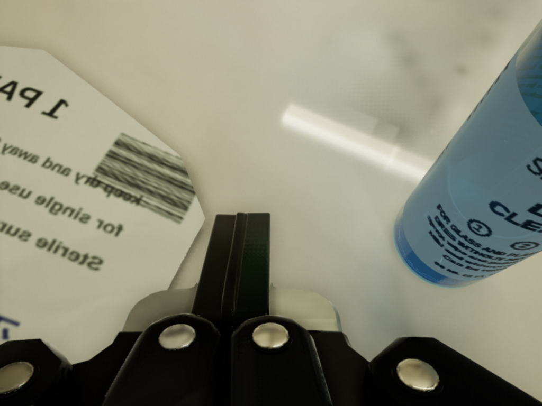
From the viewpoint of this shot, is pixel (269, 291) under 3 cm away?
Answer:
no
How far off is pixel (319, 9) from whoever took this picture? (Unit: cm)
Answer:
~16.7 cm
How far apart, point to point, are pixel (319, 9) and pixel (87, 296)? (Unit: cm)
Answer:
~13.8 cm
For pixel (18, 291) and pixel (278, 139), which is farther from the camera?
Answer:
pixel (278, 139)
Let me know the depth of pixel (87, 296). (Unit: cm)
Answer:
~11.2 cm
So how far is pixel (278, 139) from pixel (269, 291)? (Unit: cm)
Answer:
~8.2 cm
What depth does the camera see pixel (430, 16) at? (Unit: cm)
Answer:
~16.6 cm
